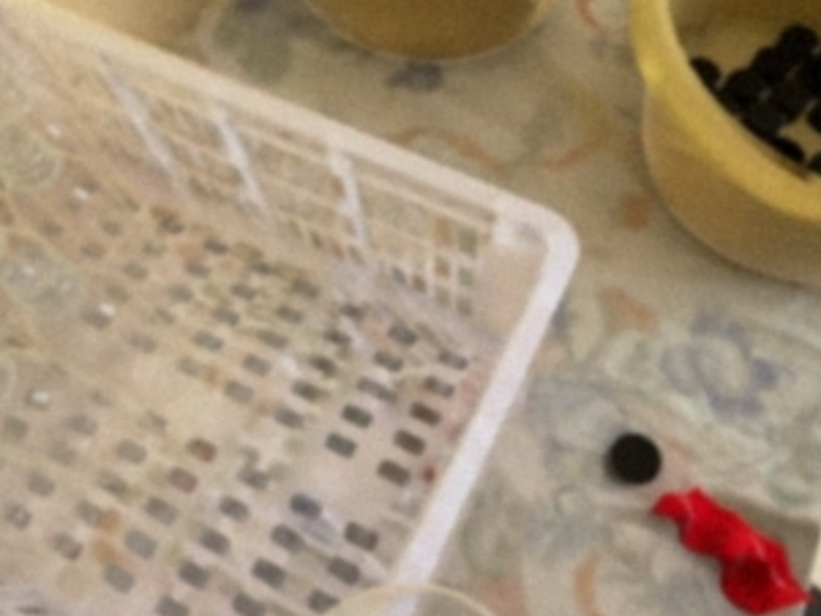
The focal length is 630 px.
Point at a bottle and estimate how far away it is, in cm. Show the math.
Position in the image: (39, 423)
Endpoints: (22, 460), (54, 357)
Size in the image = √((54 - 22)² + (460 - 357)²) = 108 px
True size ≈ 5.4 cm
Depth = focal length · true size / size in the image = 630 · 5.4 / 108 = 31.5 cm
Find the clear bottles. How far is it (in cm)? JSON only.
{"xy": [47, 521], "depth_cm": 36.4}
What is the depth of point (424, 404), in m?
0.45
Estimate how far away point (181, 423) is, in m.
0.44
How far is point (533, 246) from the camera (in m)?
0.34
